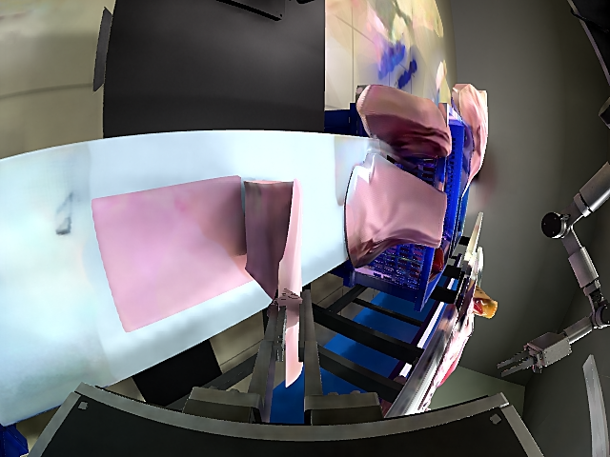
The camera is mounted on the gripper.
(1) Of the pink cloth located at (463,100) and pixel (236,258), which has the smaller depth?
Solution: pixel (236,258)
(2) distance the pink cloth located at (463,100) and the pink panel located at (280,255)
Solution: ~105.8 centimetres
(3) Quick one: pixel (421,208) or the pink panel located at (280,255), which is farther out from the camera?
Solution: pixel (421,208)
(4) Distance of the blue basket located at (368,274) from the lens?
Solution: ~95.9 centimetres
